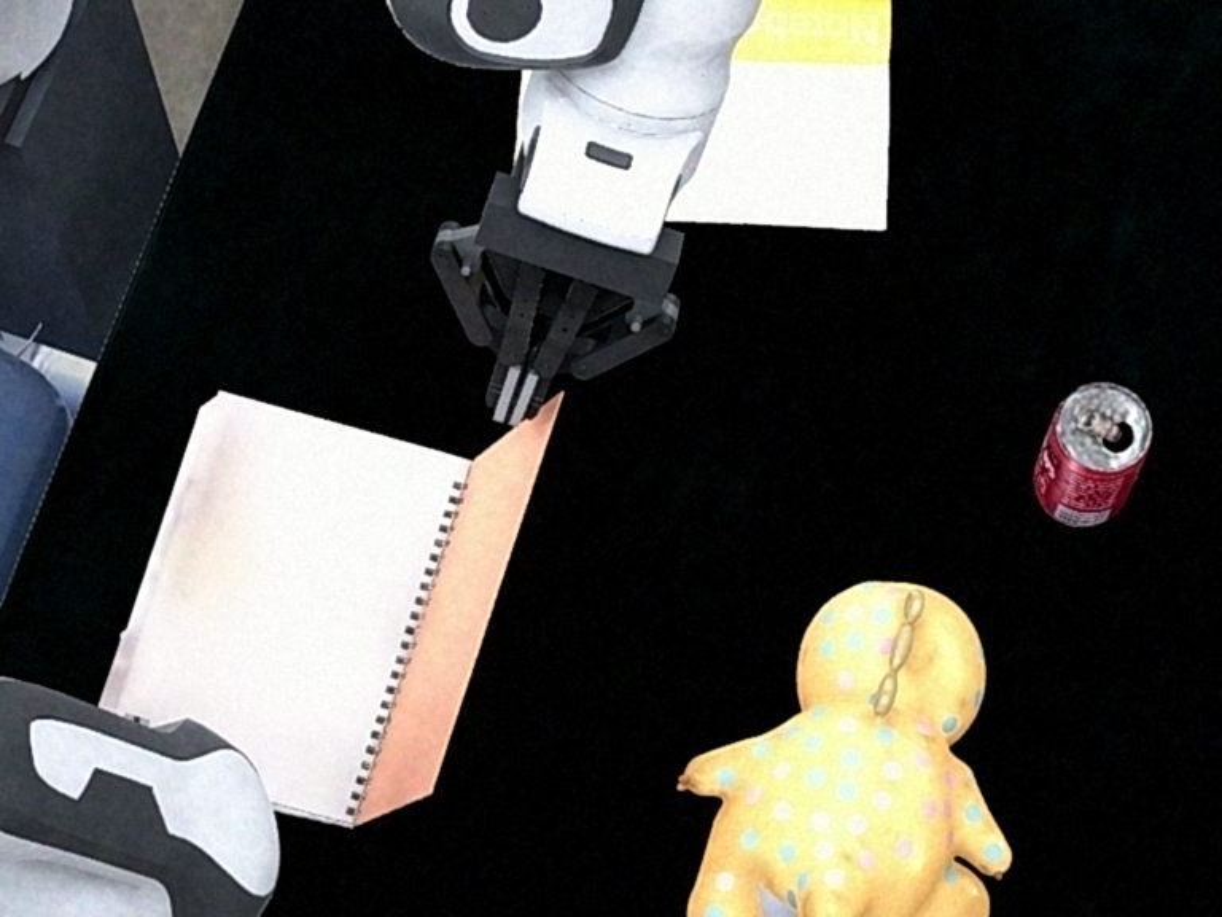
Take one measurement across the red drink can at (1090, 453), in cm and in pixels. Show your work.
Actual size ≈ 5.1 cm
Edges: (1045, 436), (1137, 472)
Apparent size = √((1137 − 1045)² + (472 − 436)²) = 99 px
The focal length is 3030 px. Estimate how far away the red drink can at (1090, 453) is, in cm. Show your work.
Depth = focal length × actual size / apparent size = 3030 × 5.1 / 99 = 156.1 cm
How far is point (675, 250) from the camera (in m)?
1.369
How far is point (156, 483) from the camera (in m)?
1.652
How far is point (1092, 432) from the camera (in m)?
1.569
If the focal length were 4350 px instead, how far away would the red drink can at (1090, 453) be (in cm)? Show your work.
Depth = focal length × actual size / apparent size = 4350 × 5.1 / 99 = 224.1 cm
